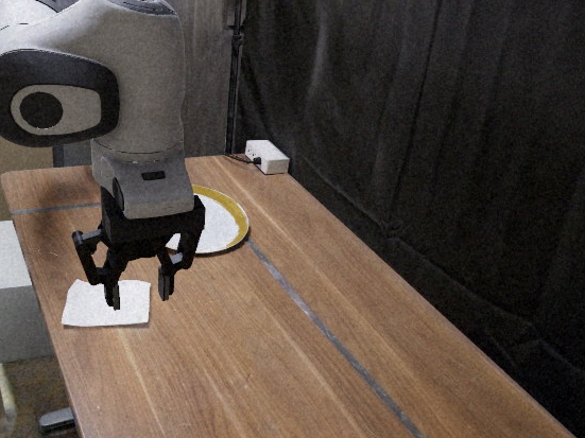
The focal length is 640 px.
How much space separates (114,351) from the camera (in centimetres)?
108.3

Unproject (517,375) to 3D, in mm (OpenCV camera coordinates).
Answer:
(419, 292, 1171)

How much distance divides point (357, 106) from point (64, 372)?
0.854 metres

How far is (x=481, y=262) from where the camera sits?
3.974ft

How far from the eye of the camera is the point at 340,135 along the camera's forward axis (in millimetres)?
1541

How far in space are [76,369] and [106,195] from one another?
512 mm

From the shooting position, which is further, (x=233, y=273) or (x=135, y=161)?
(x=233, y=273)

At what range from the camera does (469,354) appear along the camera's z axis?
1.204 metres

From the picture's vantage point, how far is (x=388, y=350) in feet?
3.881

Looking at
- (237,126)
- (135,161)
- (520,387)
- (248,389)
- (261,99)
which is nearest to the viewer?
(135,161)

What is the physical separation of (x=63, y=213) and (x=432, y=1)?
36.02 inches

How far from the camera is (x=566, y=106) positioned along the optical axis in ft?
3.408

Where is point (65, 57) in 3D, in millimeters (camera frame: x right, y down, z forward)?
(-183, -129, 521)

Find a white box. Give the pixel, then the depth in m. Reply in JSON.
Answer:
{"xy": [277, 160], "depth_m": 1.778}

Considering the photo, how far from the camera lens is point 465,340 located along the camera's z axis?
1240 mm

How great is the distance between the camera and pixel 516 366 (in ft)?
3.846

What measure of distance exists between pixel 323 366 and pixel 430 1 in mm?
717

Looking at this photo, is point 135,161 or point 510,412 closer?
point 135,161
